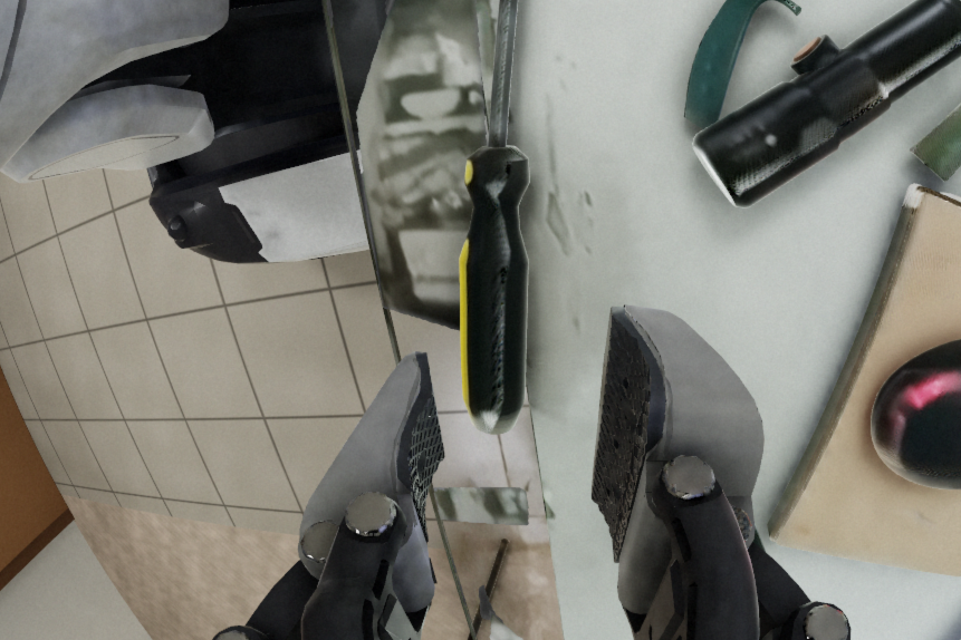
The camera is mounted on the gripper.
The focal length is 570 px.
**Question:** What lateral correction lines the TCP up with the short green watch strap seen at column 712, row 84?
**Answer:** right by 6.4 centimeters

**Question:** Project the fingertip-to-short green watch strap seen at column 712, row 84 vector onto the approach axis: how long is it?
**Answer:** about 7.5 centimeters

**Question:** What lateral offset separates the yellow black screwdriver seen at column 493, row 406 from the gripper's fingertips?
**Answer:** left by 0.6 centimeters

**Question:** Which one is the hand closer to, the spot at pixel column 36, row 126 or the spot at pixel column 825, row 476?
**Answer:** the spot at pixel column 825, row 476

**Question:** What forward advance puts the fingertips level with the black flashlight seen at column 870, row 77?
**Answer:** about 4.9 centimeters

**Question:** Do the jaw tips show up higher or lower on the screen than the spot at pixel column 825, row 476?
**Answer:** higher

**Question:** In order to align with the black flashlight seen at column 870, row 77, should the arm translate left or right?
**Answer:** right

